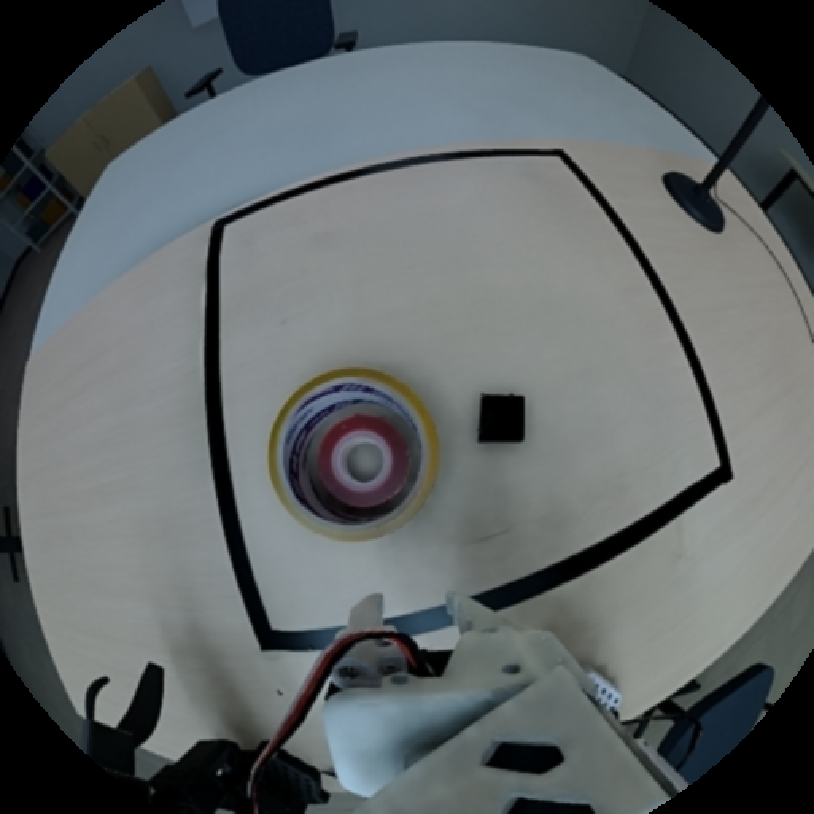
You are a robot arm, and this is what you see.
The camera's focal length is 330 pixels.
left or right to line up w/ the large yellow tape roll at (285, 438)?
left
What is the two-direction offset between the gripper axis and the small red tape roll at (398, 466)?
left 0.8 centimeters / up 6.4 centimeters
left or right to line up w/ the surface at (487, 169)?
right
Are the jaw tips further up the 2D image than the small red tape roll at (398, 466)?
no
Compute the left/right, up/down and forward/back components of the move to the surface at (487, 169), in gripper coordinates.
right 8.2 centimeters / up 36.1 centimeters / forward 8.9 centimeters
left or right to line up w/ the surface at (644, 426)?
right
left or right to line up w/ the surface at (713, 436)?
right
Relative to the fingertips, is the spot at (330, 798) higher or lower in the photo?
lower
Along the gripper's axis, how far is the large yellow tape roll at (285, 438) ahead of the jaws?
roughly 2.2 centimeters
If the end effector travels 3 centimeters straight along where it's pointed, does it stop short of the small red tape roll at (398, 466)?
yes
